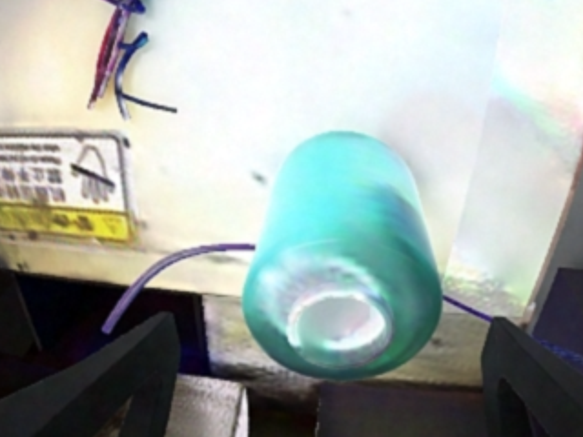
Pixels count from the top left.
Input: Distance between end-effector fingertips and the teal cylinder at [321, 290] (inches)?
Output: 0.4 inches
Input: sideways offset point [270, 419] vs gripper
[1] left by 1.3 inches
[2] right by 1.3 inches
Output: [1] left by 1.3 inches
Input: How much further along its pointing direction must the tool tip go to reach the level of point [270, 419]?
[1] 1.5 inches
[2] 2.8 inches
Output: [2] 2.8 inches
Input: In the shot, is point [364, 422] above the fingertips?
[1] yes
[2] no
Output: [2] no
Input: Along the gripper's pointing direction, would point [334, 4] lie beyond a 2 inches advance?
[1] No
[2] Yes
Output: [2] Yes
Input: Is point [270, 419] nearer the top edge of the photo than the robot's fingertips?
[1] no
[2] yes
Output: [1] no
